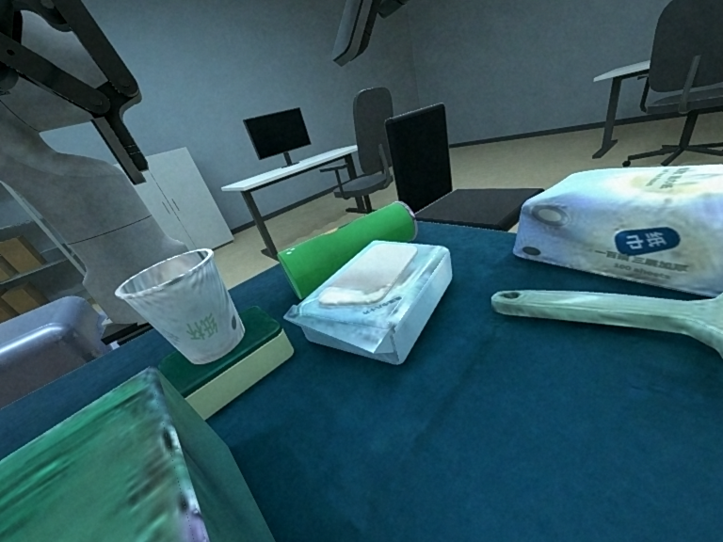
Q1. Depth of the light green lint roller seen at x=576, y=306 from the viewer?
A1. 8.2 in.

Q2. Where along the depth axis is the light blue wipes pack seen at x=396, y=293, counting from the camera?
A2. 9.4 in.

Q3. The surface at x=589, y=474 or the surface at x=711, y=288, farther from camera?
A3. The surface at x=711, y=288.

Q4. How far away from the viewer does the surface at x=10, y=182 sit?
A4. 12.8 in.

